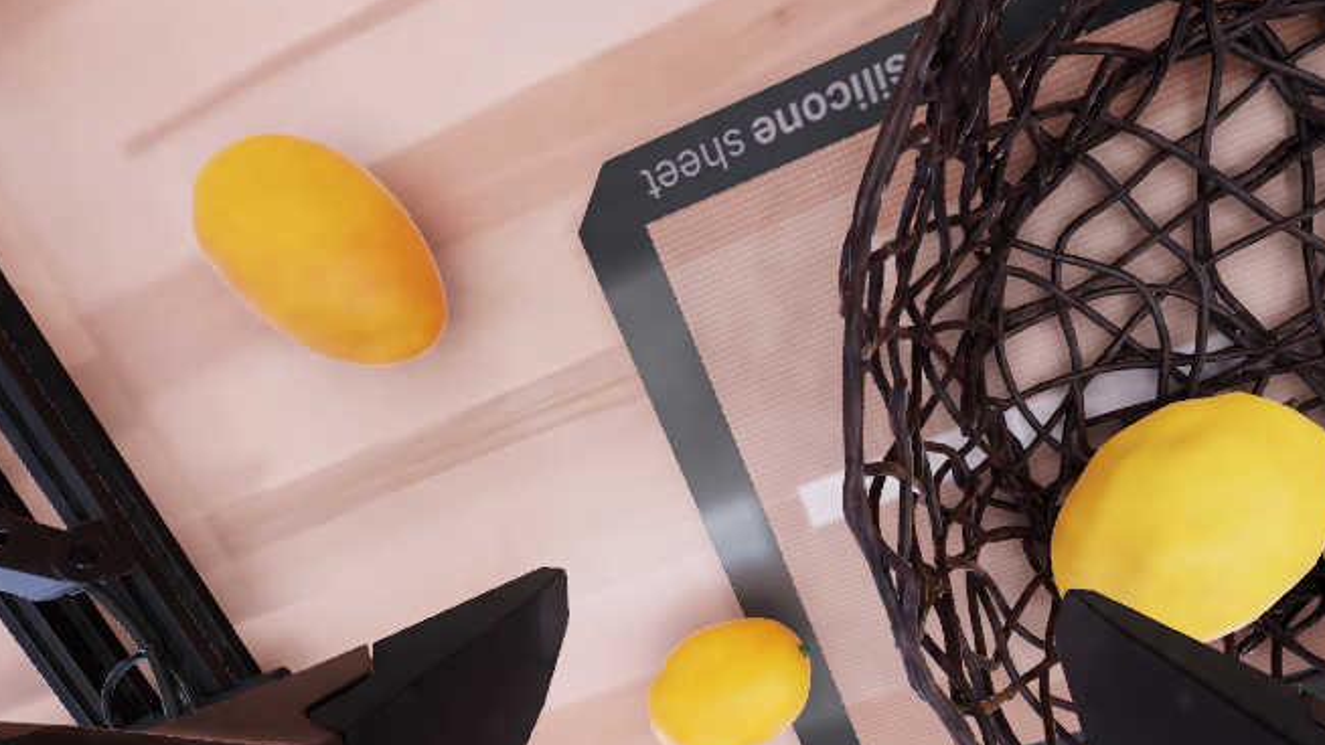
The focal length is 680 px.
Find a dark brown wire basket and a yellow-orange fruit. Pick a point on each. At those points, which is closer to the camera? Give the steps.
Dark brown wire basket: pixel (961, 31), depth: about 12.7 cm
Yellow-orange fruit: pixel (315, 284), depth: about 20.5 cm
Comparison: 12.7 < 20.5
Closer: dark brown wire basket
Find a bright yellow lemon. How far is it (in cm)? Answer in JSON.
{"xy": [1238, 527], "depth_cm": 18.6}
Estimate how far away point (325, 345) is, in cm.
21.8
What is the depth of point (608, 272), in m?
0.25
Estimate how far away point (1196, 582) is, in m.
0.19
